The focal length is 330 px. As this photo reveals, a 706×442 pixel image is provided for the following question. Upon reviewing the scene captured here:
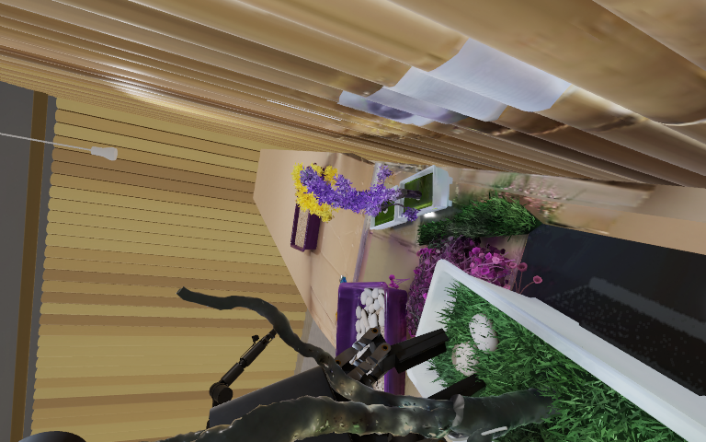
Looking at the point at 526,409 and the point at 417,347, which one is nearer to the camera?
the point at 526,409

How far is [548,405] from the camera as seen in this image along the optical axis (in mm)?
228

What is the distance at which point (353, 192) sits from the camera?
1.479 ft

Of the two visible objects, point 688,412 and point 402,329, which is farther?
point 402,329

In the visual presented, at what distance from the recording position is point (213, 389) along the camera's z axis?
1.277m

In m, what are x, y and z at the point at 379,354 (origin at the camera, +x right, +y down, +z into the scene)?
(0.023, 0.119, 0.296)

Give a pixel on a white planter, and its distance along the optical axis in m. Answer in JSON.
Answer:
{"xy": [569, 373], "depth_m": 0.224}

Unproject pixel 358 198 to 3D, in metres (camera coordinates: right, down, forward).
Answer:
(0.008, -0.031, 0.462)

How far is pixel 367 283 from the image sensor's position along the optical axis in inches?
25.23

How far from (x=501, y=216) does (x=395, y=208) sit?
0.684 ft

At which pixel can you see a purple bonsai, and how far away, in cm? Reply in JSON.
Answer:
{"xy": [418, 200], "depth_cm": 54.8}

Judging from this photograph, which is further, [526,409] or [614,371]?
[526,409]

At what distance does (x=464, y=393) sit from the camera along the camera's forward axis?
0.887ft

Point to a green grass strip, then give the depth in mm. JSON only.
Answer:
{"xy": [504, 212], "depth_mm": 401}

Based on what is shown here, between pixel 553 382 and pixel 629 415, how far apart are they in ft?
0.143

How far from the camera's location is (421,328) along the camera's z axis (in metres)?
0.346

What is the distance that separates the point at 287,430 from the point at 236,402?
0.095 m

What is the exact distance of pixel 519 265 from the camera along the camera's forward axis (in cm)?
36.9

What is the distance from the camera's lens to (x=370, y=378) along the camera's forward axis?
308 millimetres
